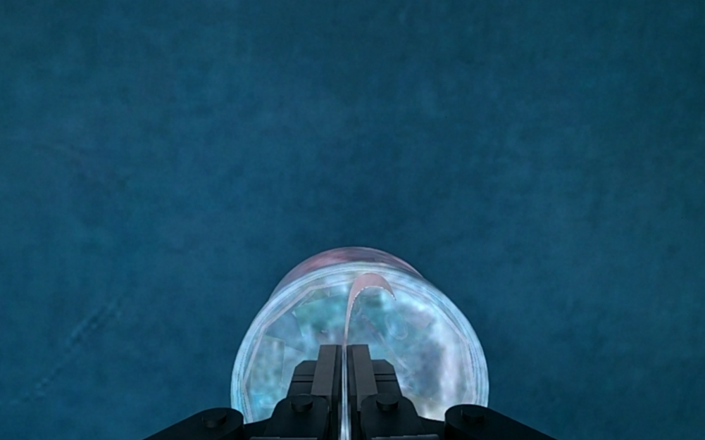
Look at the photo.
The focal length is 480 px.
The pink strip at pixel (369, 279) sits 14.8 centimetres from the camera.
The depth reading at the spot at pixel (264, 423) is 10.9 centimetres.
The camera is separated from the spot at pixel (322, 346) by 14.6 centimetres.
